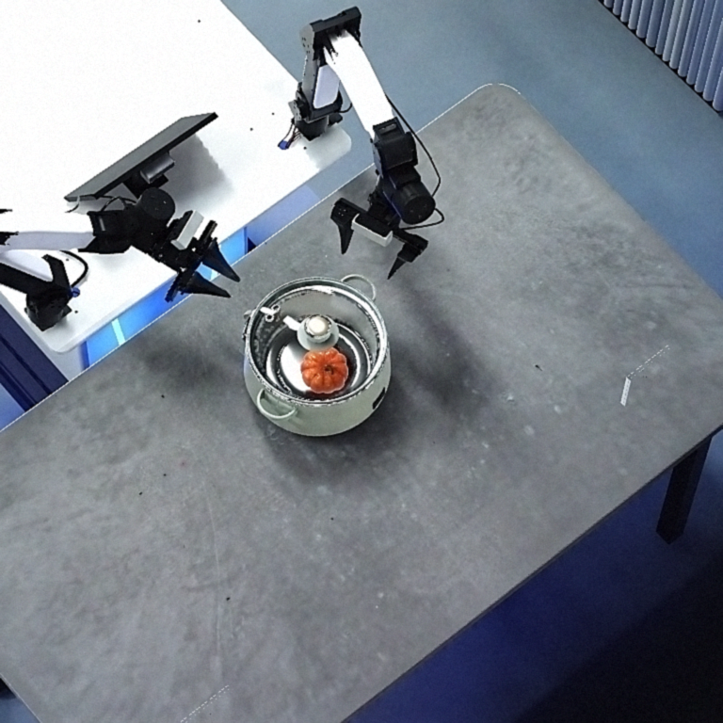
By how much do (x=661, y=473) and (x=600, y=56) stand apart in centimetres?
152.7

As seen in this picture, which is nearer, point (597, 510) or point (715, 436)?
point (597, 510)

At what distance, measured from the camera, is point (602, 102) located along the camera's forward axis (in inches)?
228.20

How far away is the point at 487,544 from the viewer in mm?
4510

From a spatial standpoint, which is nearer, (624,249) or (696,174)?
(624,249)

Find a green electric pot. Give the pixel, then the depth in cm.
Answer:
[306, 417], 450.8 cm

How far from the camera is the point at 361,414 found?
454.8 cm

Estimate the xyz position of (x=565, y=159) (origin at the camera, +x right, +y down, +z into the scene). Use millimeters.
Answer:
(365, -361, 4851)

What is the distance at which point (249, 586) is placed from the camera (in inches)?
175.99

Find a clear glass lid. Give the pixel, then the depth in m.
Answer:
(339,339), 4.499 m

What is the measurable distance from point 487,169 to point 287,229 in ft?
1.23

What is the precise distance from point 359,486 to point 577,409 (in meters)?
0.40

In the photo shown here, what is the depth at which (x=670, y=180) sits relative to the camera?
5711 mm

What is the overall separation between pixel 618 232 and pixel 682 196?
0.94m

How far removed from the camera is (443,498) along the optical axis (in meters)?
4.55

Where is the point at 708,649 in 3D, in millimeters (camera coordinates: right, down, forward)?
(670, 555, 5236)

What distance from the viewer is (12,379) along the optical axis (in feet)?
17.49

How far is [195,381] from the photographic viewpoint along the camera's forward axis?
182.66 inches

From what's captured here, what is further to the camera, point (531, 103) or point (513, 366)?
point (531, 103)
